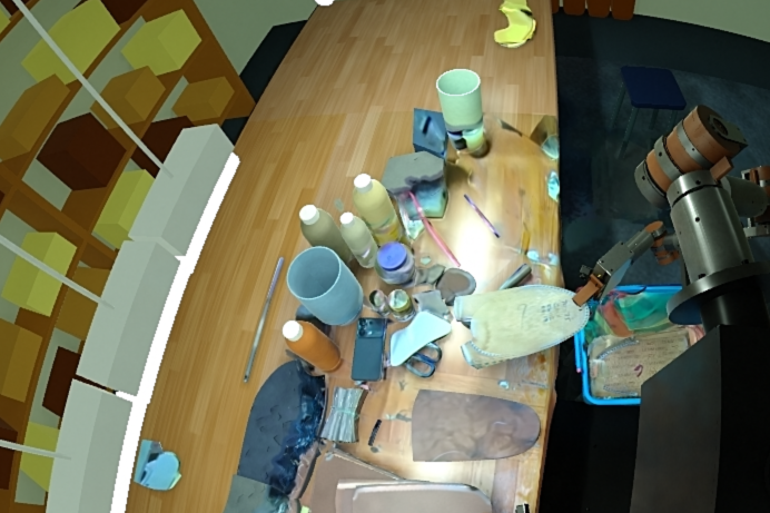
Give your best guess for how wide the light blue container is. Reply in plain English. Answer: Approximately 12.9 cm.
Need depth of the blue plastic basket located at (614, 402) from the camera. Reply in plain English. Answer: Estimated at 99.7 cm.
Estimate how far from the lens the light blue container is. Reply in plain English. Answer: Roughly 106.7 cm from the viewpoint.
